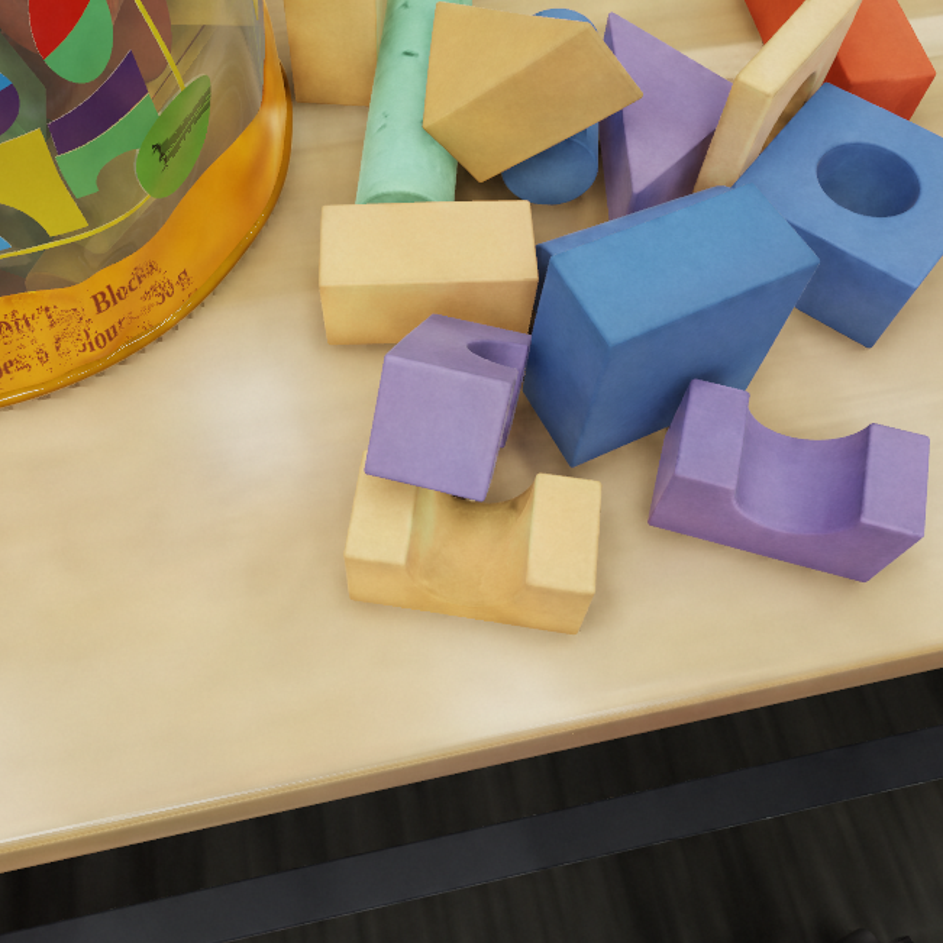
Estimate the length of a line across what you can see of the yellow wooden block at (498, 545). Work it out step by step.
Real span ~ 7.4 cm
Edges: (349, 524), (596, 559)
Span in pixels = sqrt((596 - 349)**2 + (559 - 524)**2) = 249 px
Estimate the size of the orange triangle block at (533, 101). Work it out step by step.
Real span ~ 7.4 cm
Edges: (426, 86), (613, 113)
Span in pixels = sqrt((613 - 426)**2 + (113 - 86)**2) = 189 px
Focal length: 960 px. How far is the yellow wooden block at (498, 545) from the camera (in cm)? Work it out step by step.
Distance = focal length * real span / span in pixels = 960 * 7.4 / 249 = 28.5 cm
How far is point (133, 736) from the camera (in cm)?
29.5
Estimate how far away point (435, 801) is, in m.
1.272
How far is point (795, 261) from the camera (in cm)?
28.9
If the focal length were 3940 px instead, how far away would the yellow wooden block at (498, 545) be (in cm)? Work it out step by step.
Distance = focal length * real span / span in pixels = 3940 * 7.4 / 249 = 117.1 cm
